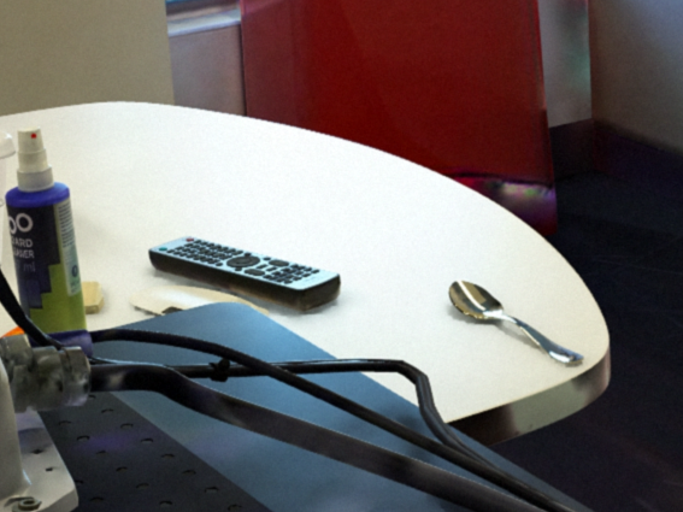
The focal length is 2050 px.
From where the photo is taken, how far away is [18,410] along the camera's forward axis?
0.959 m

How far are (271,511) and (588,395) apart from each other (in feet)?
1.981

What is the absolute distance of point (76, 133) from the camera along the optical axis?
229.9 cm

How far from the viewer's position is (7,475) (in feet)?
2.978

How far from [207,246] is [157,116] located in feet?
1.819

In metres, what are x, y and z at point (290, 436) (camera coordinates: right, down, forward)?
(-0.024, 0.086, 0.981)

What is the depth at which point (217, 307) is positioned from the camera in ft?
4.268

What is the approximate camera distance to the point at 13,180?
2.138 m

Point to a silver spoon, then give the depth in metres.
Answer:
(471,298), 1.678 metres

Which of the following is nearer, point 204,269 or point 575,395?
point 575,395

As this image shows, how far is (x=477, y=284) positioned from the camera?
1732 millimetres

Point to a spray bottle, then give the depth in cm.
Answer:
[51, 200], 158.3 cm

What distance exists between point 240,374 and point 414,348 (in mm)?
576

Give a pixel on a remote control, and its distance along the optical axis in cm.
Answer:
(211, 257), 178.9 cm

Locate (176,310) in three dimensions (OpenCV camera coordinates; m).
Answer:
(-0.139, 0.046, 1.727)

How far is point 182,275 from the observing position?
1798 mm

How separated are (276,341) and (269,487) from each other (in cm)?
20.6

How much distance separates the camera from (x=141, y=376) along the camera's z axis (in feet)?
3.212

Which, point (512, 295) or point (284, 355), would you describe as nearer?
point (284, 355)

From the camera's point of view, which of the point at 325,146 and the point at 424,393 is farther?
the point at 325,146
